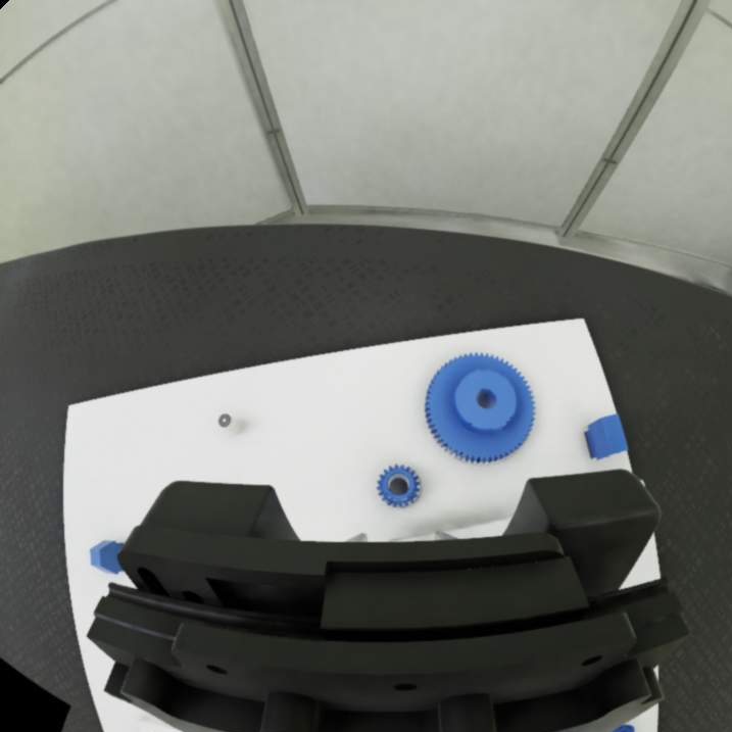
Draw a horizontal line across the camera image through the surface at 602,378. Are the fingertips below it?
Yes.
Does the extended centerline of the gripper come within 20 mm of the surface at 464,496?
No.
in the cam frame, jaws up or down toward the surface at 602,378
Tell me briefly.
It's up.
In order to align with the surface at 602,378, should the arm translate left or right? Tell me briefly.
right
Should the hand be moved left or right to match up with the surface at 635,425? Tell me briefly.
Should be right.
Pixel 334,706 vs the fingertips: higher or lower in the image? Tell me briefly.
In the image, pixel 334,706 appears lower than the fingertips.
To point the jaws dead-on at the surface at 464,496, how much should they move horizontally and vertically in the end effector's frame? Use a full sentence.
It's 35 mm right and 10 mm down in the gripper's frame.
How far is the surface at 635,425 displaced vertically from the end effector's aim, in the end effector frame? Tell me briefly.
I'd say 13 mm up.
